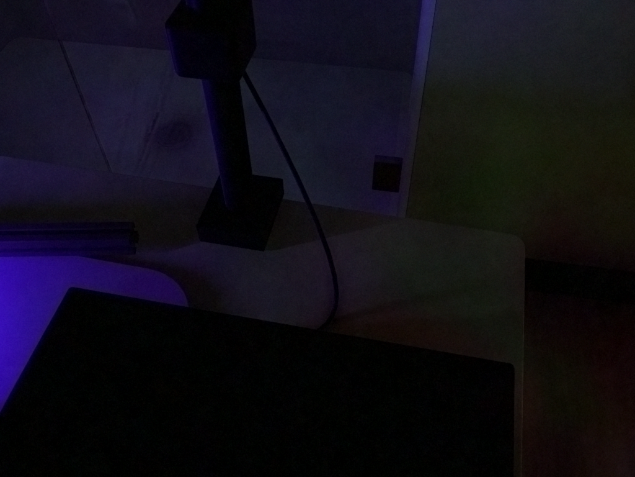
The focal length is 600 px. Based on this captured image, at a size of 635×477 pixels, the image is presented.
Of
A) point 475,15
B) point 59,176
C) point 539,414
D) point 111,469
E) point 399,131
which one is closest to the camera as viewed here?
point 111,469

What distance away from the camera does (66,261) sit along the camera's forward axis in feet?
1.982

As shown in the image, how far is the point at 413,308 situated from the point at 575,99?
700 mm

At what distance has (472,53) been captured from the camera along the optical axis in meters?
1.043

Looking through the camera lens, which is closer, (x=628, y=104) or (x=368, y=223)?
(x=368, y=223)

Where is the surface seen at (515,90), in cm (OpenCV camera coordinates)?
(35.6, -26.6, 108.4)

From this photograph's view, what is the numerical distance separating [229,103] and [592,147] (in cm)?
87.4

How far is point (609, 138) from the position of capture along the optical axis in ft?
3.692

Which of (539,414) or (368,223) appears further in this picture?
(539,414)

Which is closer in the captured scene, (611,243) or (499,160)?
(499,160)

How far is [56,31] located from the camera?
1.229m

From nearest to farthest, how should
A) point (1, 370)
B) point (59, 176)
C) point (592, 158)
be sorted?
point (1, 370)
point (59, 176)
point (592, 158)

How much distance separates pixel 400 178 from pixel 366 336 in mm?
798

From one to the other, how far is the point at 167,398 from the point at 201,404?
25mm

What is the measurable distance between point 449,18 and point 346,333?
66.5 centimetres

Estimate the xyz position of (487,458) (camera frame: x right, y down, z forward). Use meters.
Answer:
(0.112, 0.144, 0.395)

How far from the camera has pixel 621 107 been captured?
3.514 feet

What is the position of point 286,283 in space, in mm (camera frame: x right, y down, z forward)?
(-31, 44, 593)

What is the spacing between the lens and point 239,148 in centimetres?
55.5

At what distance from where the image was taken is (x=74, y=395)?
42.9cm

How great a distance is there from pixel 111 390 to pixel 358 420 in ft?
0.580

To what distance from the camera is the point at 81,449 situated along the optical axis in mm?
404

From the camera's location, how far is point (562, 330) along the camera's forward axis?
141.8cm
